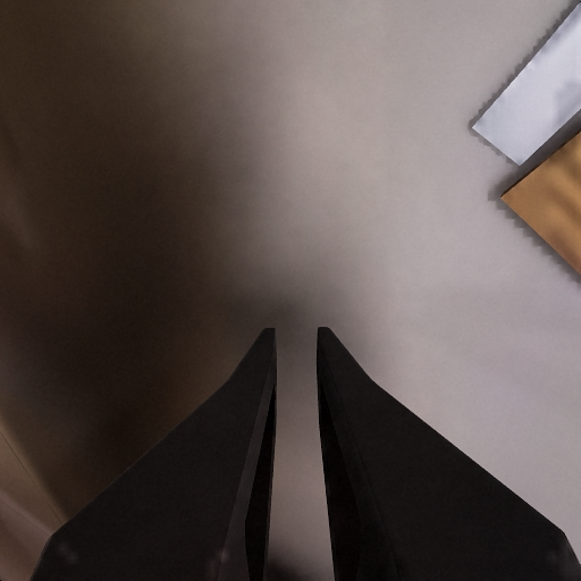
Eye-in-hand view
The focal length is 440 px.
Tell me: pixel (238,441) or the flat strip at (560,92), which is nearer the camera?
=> Should be pixel (238,441).
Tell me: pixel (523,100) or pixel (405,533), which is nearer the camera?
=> Should be pixel (405,533).
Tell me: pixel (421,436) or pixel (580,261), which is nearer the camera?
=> Should be pixel (421,436).
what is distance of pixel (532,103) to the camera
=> 8.8 centimetres or so.
